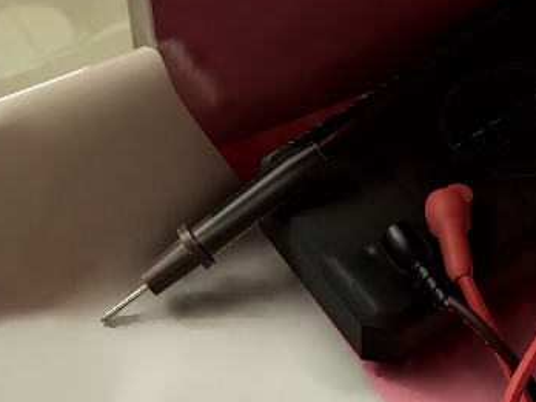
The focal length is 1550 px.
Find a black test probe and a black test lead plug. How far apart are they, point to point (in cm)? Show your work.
Black test probe: pixel (248, 202), depth ≈ 38.3 cm
Black test lead plug: pixel (410, 261), depth ≈ 36.4 cm
Offset across the image ≈ 4.0 cm
Depth offset = 38.3 - 36.4 = 1.9 cm
Distance = √(offset across the image² + depth offset²) = √(4.0² + 1.9²) = 4.4 cm
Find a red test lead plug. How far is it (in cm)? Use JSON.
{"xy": [439, 211], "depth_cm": 37.2}
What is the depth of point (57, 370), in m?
0.38
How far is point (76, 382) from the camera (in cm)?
37.7
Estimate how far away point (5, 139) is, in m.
0.39
